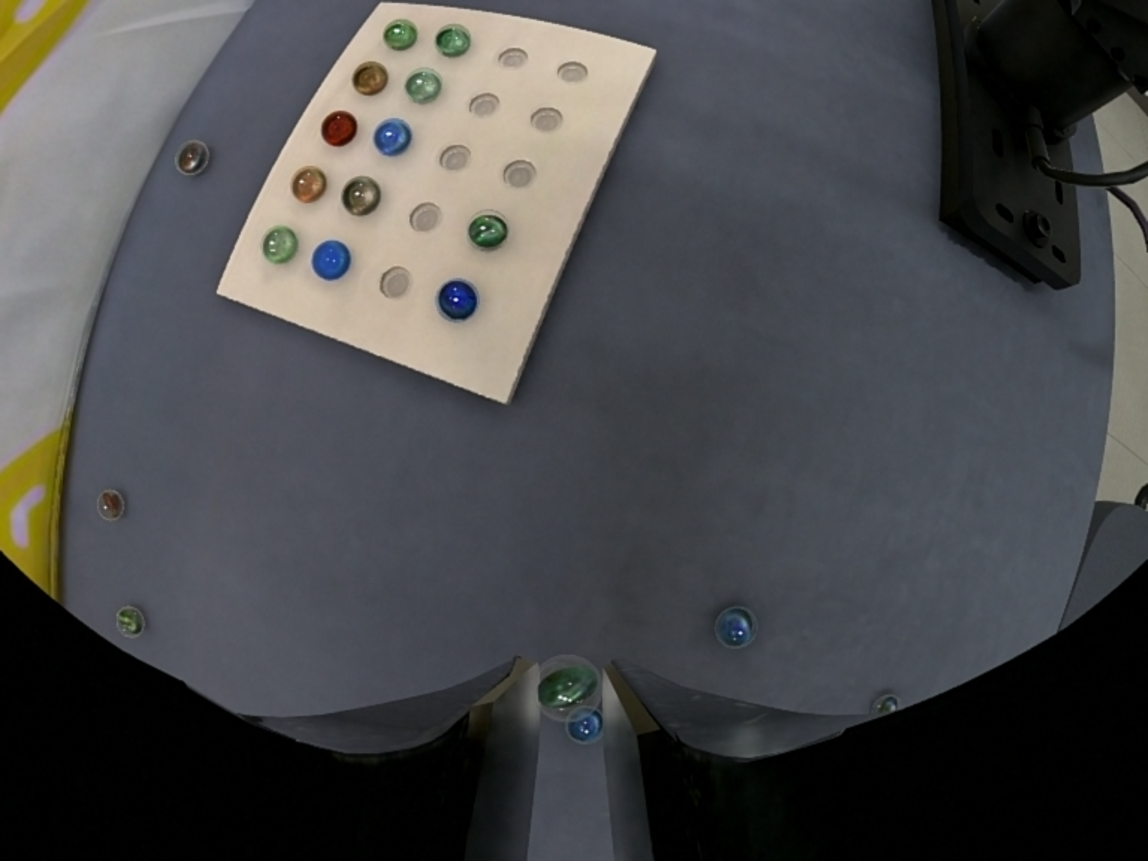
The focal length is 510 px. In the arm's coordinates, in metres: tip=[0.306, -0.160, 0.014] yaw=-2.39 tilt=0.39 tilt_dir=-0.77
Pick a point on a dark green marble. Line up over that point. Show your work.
Dark green marble: pixel (489, 230)
Going straight down, the gripper lands at: (574, 569)
Error right in the picture ≈ -0.025 m
Error up in the picture ≈ 0.104 m
Picture right, in the arm's axes = (cos(yaw), sin(yaw)) = (cos(-2.39), sin(-2.39)) = (-0.731, -0.683)
Picture up, in the arm's axes = (-sin(yaw), cos(yaw)) = (0.683, -0.731)
Move = error right × picture right + error up × picture up = -0.025 × (-0.731, -0.683) + 0.104 × (0.683, -0.731) = (0.089, -0.059) m
Goal = tip + move = (0.306, -0.160) + (0.089, -0.059) = (0.395, -0.219) m
Distance to move = √(0.089² + (-0.059)²) = 0.107 m
Lined up before moving (within 0.02 m)? 0.107 ≥ 0.02, so no
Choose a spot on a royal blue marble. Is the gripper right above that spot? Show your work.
Royal blue marble: pixel (455, 299)
Going straight down, the gripper lands at: (574, 569)
Error right in the picture ≈ -0.034 m
Error up in the picture ≈ 0.082 m
Picture right, in the arm's axes = (cos(yaw), sin(yaw)) = (cos(-2.39), sin(-2.39)) = (-0.731, -0.683)
Picture up, in the arm's axes = (-sin(yaw), cos(yaw)) = (0.683, -0.731)
Move = error right × picture right + error up × picture up = -0.034 × (-0.731, -0.683) + 0.082 × (0.683, -0.731) = (0.081, -0.037) m
Goal = tip + move = (0.306, -0.160) + (0.081, -0.037) = (0.387, -0.197) m
Distance to move = √(0.081² + (-0.037)²) = 0.089 m
Lined up (within 0.02 m)? 0.089 ≥ 0.02, so no
